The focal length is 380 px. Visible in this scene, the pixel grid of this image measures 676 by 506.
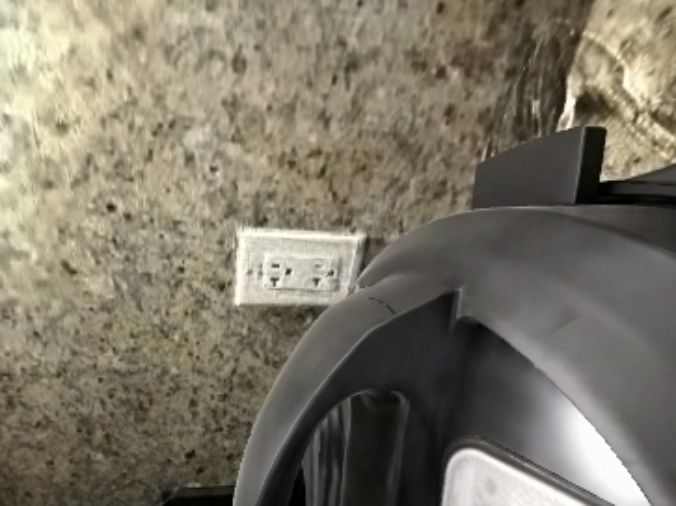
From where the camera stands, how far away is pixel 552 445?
7.6 cm

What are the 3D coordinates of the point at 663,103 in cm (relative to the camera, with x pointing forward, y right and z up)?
(32.6, 19.9, 8.5)

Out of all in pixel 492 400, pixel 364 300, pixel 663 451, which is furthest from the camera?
pixel 364 300

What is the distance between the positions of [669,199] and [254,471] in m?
0.119

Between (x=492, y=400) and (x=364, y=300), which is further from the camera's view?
(x=364, y=300)

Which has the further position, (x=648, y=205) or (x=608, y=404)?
(x=648, y=205)

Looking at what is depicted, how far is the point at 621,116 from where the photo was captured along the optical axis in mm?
350

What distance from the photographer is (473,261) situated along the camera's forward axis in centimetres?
10.2

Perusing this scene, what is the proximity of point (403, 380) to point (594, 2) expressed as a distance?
0.395 meters

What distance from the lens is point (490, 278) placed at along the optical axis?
95mm

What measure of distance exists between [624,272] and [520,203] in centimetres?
5.6

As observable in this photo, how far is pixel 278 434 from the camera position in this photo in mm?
90

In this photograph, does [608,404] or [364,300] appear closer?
[608,404]

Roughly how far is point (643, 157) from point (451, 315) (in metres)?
0.294

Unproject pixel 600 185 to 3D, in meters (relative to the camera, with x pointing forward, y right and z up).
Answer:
(0.123, 0.064, 0.013)

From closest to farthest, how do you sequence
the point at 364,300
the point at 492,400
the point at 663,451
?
the point at 663,451 → the point at 492,400 → the point at 364,300

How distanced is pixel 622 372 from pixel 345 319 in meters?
0.057

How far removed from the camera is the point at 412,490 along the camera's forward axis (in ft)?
0.311

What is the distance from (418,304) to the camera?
99 millimetres

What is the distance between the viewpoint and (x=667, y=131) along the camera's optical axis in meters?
0.320

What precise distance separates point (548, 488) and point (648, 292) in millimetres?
38

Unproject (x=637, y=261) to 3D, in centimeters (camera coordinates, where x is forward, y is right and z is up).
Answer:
(7.8, 4.8, -0.4)

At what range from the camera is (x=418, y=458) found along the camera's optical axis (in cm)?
9.6
